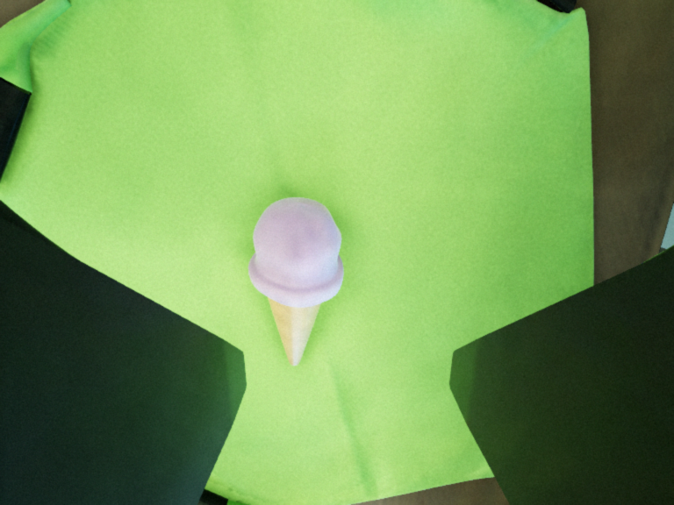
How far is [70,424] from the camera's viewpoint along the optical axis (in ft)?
0.119

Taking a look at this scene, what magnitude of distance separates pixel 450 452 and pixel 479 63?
21.0 centimetres

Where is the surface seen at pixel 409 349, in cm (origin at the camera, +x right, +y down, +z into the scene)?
(3.9, 5.2, 18.8)

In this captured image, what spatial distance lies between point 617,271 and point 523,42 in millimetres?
123

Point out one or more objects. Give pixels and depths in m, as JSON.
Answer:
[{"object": "purple ice cream cone", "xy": [288, 250], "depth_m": 0.126}]

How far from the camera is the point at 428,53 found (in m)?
0.146

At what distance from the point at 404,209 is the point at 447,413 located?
0.403 feet

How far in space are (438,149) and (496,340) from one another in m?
0.110

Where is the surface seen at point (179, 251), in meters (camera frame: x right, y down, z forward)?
(-0.076, -0.001, 0.168)

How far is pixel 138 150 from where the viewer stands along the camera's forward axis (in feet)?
0.505

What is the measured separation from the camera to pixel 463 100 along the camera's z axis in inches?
5.98

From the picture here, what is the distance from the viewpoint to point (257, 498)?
215 millimetres

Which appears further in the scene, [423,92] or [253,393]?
[253,393]

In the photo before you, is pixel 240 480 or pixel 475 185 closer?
pixel 475 185

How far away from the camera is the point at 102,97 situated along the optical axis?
147 mm

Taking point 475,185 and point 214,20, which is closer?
point 214,20

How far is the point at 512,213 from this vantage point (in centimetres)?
16.7

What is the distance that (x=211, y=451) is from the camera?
2.84 inches
